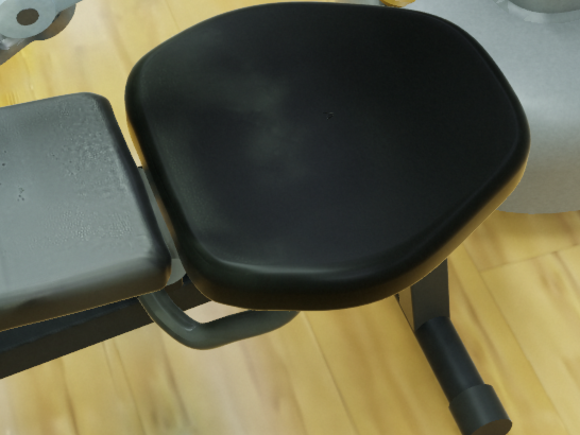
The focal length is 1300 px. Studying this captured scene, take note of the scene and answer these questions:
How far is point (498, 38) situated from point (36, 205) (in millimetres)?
670

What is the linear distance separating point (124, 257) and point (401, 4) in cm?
63.6

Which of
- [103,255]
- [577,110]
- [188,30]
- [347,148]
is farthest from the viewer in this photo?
[577,110]

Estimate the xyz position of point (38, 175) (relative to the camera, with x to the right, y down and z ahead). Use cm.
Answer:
(-23.3, -3.9, 120.8)

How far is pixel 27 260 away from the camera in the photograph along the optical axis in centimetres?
114.7

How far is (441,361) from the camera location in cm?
156.8

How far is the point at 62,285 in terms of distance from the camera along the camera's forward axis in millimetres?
1137

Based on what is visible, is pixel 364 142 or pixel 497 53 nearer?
pixel 364 142

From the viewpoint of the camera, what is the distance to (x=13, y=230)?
1.165m

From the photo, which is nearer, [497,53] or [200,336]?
[200,336]

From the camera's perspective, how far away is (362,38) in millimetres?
1337

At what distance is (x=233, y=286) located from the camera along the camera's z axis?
1.169m

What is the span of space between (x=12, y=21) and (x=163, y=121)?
23.4 cm

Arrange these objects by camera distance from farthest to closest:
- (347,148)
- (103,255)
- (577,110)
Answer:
(577,110) > (347,148) > (103,255)

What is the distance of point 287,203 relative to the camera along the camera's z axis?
1.205 m

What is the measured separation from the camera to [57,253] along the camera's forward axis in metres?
1.155

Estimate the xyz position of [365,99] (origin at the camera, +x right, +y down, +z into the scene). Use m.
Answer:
(0.075, -0.118, 1.284)

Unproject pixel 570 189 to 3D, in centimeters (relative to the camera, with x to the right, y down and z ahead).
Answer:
(35.7, -3.6, 163.8)

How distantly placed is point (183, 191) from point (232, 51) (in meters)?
0.185

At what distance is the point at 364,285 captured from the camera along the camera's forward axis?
1168 millimetres

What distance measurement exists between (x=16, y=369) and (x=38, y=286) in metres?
0.261

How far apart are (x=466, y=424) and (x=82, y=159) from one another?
0.577 meters

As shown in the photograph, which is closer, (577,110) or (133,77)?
(133,77)
